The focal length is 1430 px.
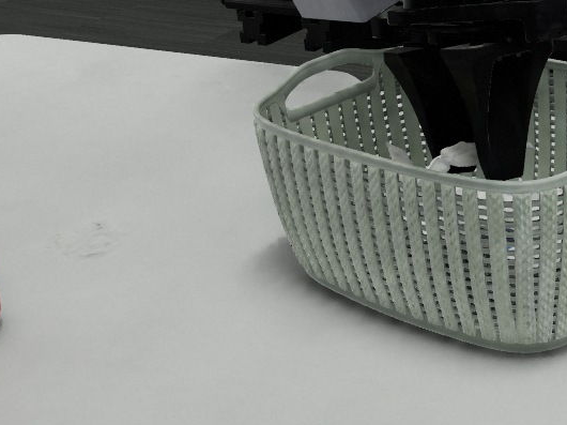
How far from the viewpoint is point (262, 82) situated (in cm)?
110.3

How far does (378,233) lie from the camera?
2.248 feet

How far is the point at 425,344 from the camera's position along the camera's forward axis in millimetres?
694

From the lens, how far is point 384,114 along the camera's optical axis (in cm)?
82.7

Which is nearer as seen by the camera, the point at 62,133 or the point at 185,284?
the point at 185,284

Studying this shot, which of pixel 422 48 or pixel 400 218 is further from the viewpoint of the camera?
pixel 422 48

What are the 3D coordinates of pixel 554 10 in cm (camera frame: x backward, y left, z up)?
(-65.9, -12.6, 9.4)

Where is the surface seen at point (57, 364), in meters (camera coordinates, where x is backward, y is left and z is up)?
(-0.721, 0.114, -0.076)

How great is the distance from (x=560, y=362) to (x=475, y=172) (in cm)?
19.2

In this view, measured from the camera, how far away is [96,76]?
1171 millimetres

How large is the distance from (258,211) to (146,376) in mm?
197

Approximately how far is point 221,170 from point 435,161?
9.80 inches

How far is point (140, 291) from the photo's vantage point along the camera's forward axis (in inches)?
30.99

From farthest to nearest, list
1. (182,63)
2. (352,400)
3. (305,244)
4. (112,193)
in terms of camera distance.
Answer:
(182,63)
(112,193)
(305,244)
(352,400)

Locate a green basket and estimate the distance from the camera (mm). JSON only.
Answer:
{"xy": [293, 164], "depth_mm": 719}

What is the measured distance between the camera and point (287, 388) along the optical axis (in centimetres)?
67.2

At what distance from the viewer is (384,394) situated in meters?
0.66

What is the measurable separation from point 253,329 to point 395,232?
10.1 cm
